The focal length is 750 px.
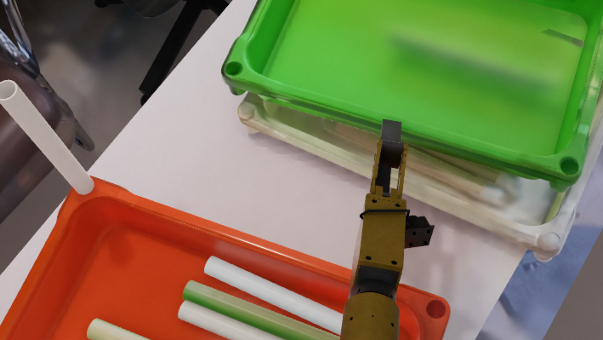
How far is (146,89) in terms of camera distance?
6.032 ft

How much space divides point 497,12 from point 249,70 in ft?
1.180

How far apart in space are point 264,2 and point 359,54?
14.7 cm

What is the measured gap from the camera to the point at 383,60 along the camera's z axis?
1.011m

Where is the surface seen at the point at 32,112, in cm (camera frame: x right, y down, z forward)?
(-25.4, -5.5, 70.7)

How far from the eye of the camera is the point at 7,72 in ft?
4.902

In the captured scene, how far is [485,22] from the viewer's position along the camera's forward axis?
1022 mm

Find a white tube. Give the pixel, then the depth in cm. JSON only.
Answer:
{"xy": [24, 117], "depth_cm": 70.1}

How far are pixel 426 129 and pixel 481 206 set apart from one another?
0.519ft

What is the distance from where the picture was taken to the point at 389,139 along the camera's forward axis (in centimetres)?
81.6

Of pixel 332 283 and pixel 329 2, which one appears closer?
pixel 332 283

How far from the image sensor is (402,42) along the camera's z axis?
1.020 metres

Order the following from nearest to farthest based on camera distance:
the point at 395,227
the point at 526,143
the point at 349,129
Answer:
the point at 395,227 < the point at 526,143 < the point at 349,129

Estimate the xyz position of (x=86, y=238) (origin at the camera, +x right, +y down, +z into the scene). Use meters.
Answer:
(-0.254, 0.080, 0.883)

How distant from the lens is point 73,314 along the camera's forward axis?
2.871 ft

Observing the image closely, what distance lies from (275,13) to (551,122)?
38.7 cm

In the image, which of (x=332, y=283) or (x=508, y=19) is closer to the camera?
(x=332, y=283)

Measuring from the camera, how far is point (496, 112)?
96.6 centimetres
